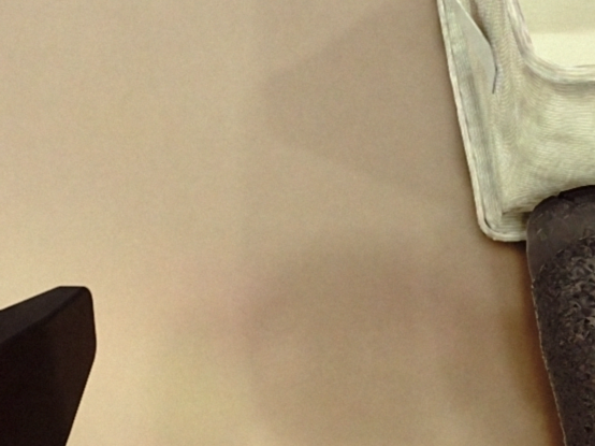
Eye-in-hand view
- axial distance tip to the point at (469, 428) (inches): 9.2
- axial distance tip to the point at (189, 269) (inches): 11.7
- axial distance tip to the point at (395, 89) (inches): 15.6
- side offset from the gripper to the point at (189, 269) (inches; use signs: + is right): -3.8
- the point at (469, 428) L/R of the gripper: right
- wrist image vertical delta from the gripper axis to the point at (469, 428) (inches; count down as positive): 7.2
